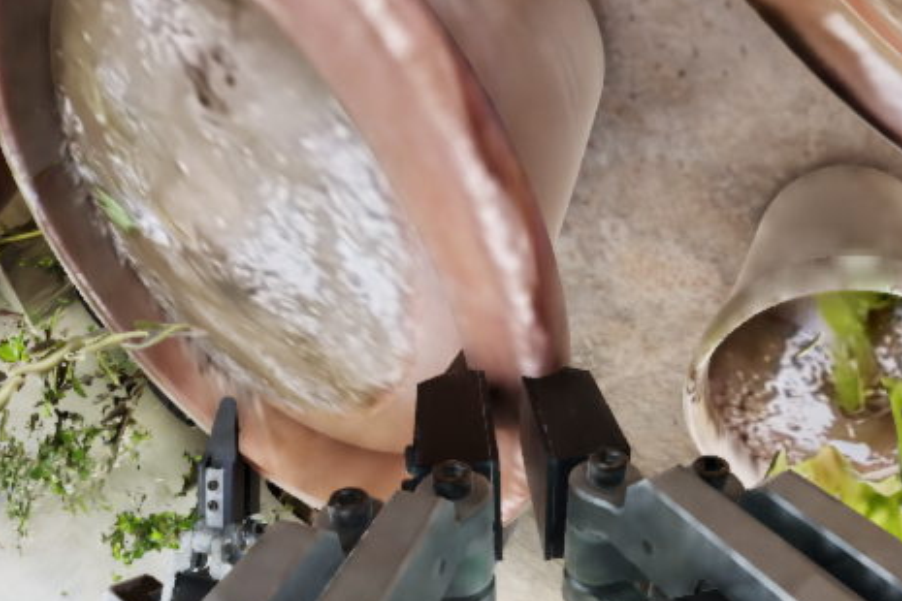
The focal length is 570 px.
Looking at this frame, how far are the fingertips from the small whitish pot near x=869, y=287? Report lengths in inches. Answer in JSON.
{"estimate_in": 4.8}
